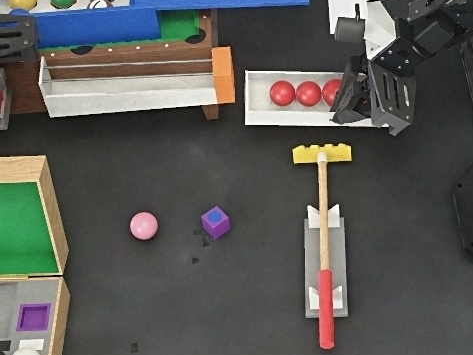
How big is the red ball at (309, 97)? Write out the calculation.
Real size ≈ 2.9 cm
Endpoints: (309, 81), (309, 107)
Size in pixels = 107 - 81 = 26 px
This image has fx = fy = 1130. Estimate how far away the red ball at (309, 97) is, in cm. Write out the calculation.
Distance = focal length * real size / size in pixels = 1130 * 2.9 / 26 = 126.0 cm
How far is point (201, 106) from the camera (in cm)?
137.4
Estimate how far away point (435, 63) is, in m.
1.404
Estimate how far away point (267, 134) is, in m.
1.343
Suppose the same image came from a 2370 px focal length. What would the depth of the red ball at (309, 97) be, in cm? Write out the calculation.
Distance = focal length * real size / size in pixels = 2370 * 2.9 / 26 = 264.3 cm
